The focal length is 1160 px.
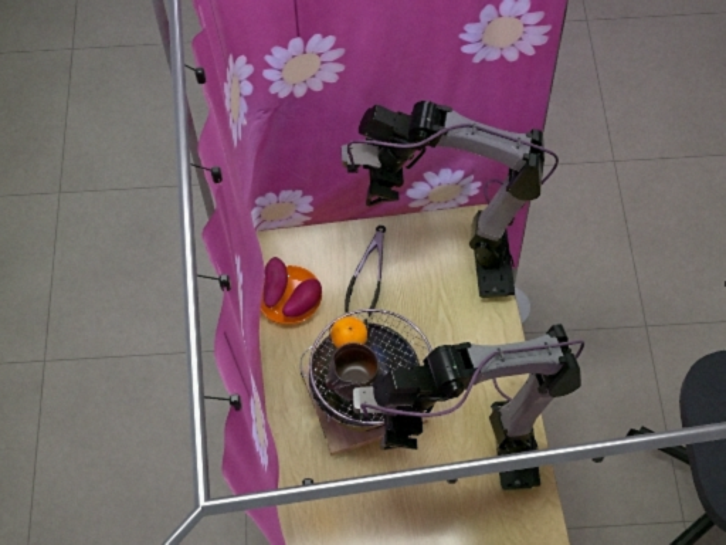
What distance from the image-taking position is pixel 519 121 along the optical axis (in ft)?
8.32

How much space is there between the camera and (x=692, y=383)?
9.413ft

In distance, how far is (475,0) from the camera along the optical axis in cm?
218.8

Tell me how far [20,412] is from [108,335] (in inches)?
13.28

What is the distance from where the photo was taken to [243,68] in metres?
2.23

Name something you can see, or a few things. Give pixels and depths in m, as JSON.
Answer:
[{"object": "booth curtain", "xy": [243, 312], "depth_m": 2.129}, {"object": "purple sweet potato", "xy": [306, 300], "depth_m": 2.646}]

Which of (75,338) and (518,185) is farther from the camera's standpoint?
(75,338)

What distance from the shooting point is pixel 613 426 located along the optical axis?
10.923ft

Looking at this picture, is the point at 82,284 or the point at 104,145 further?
the point at 104,145

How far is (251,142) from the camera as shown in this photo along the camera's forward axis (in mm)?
2368

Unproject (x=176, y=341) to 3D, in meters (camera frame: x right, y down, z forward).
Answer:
(-0.560, 0.206, 3.494)

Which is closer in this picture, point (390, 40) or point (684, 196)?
point (390, 40)

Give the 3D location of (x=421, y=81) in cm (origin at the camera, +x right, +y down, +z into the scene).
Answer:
(12.1, -39.4, 240.3)

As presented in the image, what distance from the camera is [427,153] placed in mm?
2631

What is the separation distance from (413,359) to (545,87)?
639mm

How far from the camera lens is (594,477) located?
3.26m

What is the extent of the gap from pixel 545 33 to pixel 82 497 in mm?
1860

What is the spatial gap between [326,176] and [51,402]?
1.28 metres
